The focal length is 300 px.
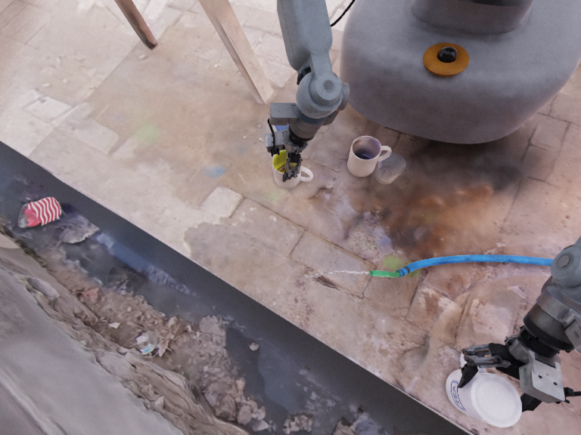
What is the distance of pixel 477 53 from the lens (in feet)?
2.402

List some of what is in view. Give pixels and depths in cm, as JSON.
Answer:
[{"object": "hose", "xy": [450, 260], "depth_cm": 81.9}, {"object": "white mug", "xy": [487, 389], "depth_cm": 58.9}, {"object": "clear drinking glass", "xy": [393, 167], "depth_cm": 93.3}, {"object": "red striped wrapper", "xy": [38, 217], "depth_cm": 130.6}]

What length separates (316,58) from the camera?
1.960ft

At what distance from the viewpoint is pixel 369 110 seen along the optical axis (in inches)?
35.09

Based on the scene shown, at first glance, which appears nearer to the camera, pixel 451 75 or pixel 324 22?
pixel 324 22

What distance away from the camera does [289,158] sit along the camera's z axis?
0.796 metres

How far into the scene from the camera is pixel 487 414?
1.886 ft

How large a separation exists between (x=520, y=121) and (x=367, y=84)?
1.247ft

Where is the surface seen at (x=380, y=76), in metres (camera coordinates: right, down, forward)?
(0.220, -0.351, 0.780)

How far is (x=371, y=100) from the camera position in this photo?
2.795ft

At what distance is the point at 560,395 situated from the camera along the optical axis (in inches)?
19.02

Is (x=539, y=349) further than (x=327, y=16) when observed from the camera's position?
No

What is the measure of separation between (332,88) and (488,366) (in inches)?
22.70

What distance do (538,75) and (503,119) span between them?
10.1 centimetres

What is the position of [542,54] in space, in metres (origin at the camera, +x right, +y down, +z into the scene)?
(0.548, -0.357, 0.722)

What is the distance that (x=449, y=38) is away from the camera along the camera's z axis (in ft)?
2.464

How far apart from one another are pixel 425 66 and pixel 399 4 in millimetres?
208
